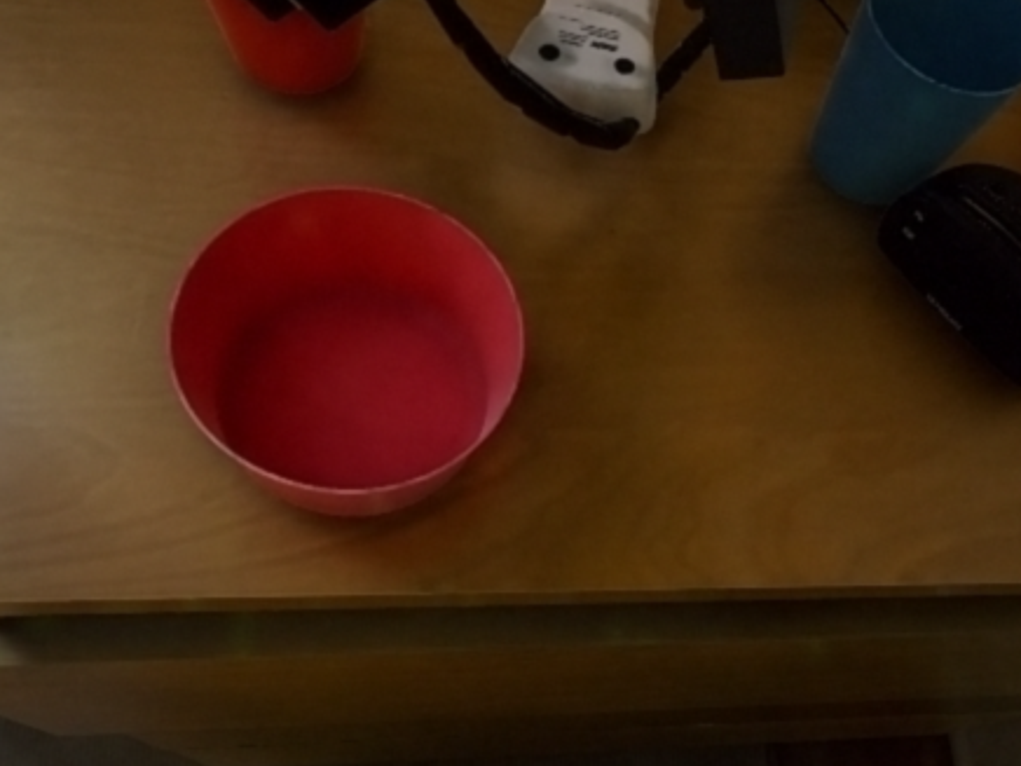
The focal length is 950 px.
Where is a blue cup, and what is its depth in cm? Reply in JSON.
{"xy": [891, 78], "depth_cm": 37.1}
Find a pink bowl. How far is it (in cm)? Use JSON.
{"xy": [380, 373], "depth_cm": 37.1}
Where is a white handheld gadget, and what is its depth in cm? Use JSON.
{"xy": [610, 71], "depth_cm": 39.1}
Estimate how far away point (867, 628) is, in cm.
41.4
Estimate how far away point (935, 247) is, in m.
0.407
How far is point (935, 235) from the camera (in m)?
0.404
